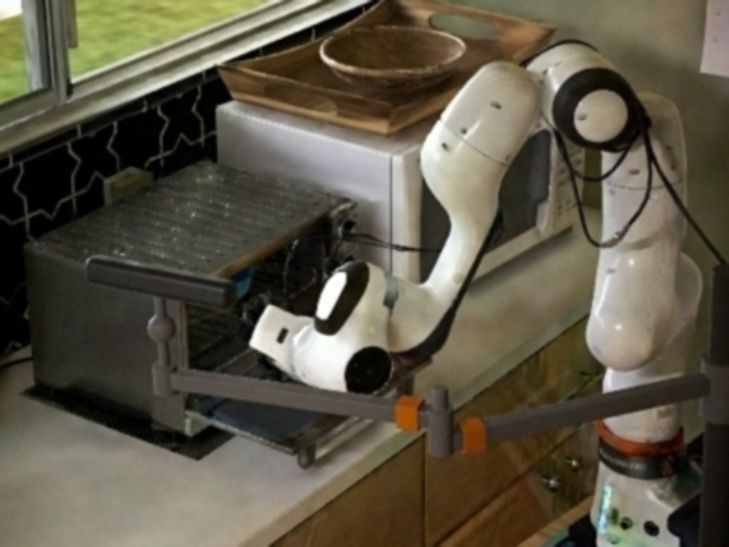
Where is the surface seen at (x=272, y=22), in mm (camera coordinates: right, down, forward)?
(-168, -459, 3526)

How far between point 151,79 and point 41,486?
84.9 cm

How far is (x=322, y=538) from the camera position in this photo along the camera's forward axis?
2.726 meters

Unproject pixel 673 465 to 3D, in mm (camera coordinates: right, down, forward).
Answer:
(423, 263, 2654)

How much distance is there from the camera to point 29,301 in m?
2.856

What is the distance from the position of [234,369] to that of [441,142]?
0.562m

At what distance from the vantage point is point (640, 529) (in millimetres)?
2697

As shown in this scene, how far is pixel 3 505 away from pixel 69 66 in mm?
801

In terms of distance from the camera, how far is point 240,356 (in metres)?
2.893

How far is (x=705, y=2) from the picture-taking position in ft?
10.858

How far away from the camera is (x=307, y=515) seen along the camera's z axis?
2.674 meters

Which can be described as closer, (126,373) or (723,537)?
(723,537)

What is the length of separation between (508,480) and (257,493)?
62.5cm

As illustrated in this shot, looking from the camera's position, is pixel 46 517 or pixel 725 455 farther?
pixel 46 517

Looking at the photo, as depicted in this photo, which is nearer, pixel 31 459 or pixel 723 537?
pixel 723 537

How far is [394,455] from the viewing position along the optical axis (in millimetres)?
2845

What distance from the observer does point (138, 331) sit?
2.739 meters
